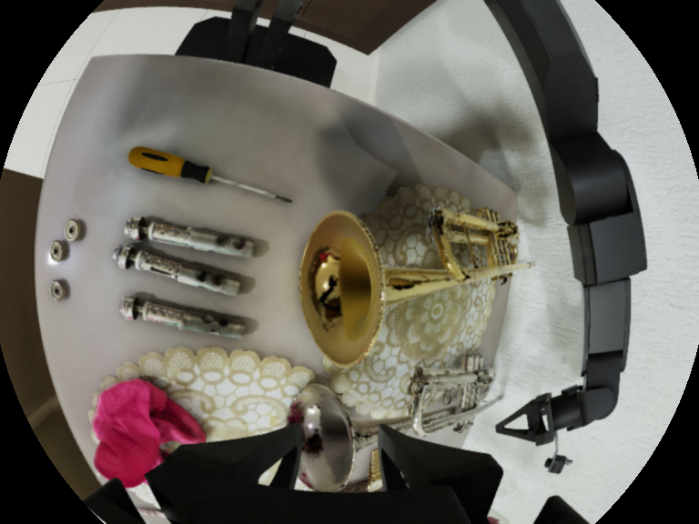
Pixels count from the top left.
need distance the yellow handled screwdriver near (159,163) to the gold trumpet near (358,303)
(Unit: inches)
I get 8.7 inches.

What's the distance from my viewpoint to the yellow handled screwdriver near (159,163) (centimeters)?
It's 15.3 centimeters away.

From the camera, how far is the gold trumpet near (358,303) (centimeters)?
About 23.0 centimeters.

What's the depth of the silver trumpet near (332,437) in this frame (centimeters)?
I'd estimate 23.7 centimeters.

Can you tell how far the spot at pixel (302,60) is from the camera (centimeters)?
Estimated at 70.1 centimeters.

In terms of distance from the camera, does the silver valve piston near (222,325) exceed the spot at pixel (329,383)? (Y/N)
N

